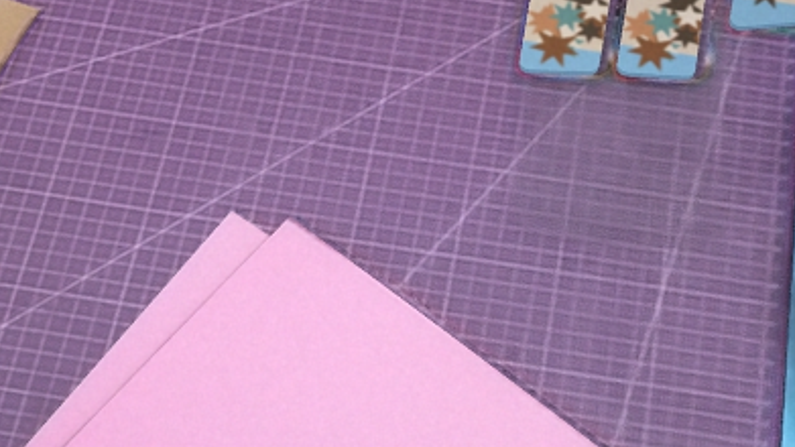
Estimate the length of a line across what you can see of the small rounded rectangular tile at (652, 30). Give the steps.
True size ≈ 4.0 cm
Endpoints: (622, 27), (699, 37)
Apparent size = √((699 − 622)² + (37 − 27)²) = 78 px
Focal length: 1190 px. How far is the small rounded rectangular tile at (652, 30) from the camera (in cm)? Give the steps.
Depth = focal length × true size / apparent size = 1190 × 4.0 / 78 = 61.0 cm
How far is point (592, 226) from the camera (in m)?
0.58
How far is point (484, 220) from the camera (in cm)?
58.2
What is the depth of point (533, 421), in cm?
54.1
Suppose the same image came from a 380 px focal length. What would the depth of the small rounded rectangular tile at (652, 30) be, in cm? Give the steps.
Depth = focal length × true size / apparent size = 380 × 4.0 / 78 = 19.5 cm
